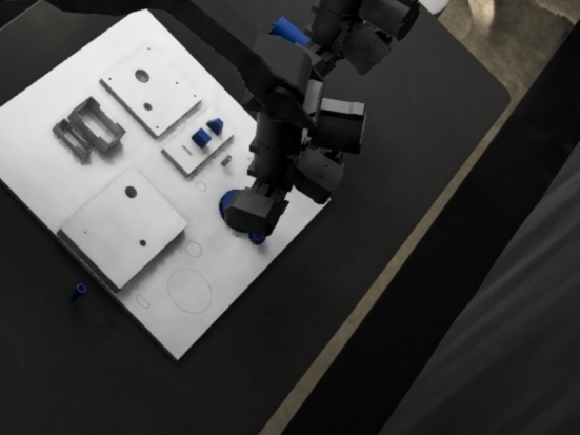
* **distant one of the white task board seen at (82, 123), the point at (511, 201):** the point at (511, 201)
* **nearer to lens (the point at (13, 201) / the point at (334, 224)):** the point at (13, 201)
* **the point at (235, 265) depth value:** 1.81 m
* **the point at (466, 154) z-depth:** 2.15 m
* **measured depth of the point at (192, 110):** 1.89 m
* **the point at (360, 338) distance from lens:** 3.00 m
